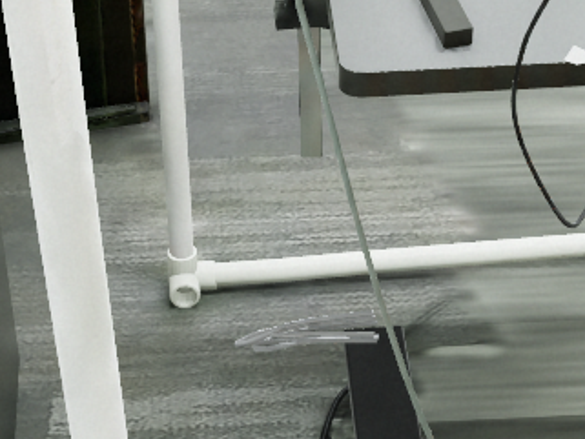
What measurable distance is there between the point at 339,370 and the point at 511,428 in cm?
24.2

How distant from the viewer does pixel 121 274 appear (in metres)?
2.50

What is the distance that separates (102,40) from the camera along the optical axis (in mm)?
2718

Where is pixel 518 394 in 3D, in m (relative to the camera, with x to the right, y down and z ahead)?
(0.293, 0.226, 2.293)

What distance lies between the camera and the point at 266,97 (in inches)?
111.73

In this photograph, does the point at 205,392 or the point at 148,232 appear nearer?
the point at 205,392

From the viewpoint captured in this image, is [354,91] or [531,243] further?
[531,243]

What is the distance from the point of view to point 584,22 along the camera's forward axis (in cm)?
132.4

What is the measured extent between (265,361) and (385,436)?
321mm

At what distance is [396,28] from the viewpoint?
132.3 centimetres

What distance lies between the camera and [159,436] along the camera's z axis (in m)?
2.25

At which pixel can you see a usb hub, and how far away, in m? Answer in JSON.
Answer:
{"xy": [454, 30], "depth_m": 1.290}

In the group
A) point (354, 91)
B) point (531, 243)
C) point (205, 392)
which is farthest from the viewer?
point (531, 243)

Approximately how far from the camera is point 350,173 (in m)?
2.67

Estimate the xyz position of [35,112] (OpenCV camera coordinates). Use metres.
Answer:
(-0.127, -0.053, 0.878)

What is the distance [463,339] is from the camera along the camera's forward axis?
7.800 feet

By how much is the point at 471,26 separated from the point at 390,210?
1.31 meters

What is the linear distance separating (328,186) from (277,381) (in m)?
0.43
